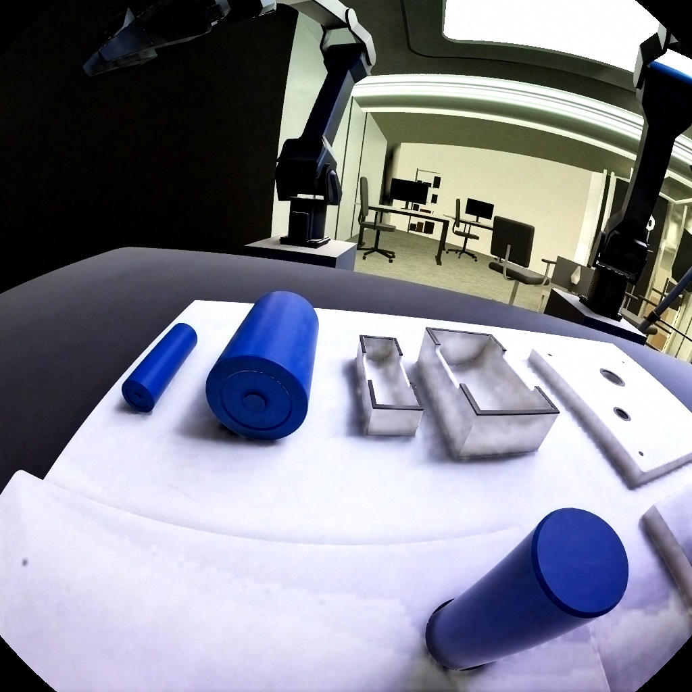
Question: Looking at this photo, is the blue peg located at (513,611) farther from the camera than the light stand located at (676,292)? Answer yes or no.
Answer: no

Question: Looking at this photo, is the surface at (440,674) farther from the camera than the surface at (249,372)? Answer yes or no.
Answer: no

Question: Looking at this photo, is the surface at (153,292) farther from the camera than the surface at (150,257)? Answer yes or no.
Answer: no

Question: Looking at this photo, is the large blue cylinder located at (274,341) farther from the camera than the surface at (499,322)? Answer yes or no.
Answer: no

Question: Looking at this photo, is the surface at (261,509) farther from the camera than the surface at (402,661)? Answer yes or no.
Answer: yes

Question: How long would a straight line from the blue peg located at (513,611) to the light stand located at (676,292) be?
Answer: about 880 millimetres

